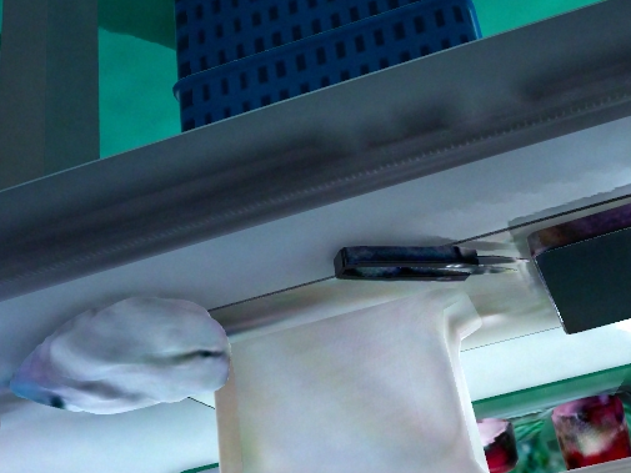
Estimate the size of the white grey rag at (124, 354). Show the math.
Actual size ≈ 12.1 cm
Edges: (11, 376), (227, 335)
Apparent size = √((227 - 11)² + (376 - 335)²) = 220 px
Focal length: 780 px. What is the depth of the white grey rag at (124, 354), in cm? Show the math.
Distance from the camera = focal length · actual size / apparent size = 780 · 12.1 / 220 = 42.9 cm
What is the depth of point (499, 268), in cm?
44.1
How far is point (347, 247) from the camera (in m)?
0.393
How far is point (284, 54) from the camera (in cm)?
103.8
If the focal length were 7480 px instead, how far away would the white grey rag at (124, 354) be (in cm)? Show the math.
Distance from the camera = focal length · actual size / apparent size = 7480 · 12.1 / 220 = 411.4 cm
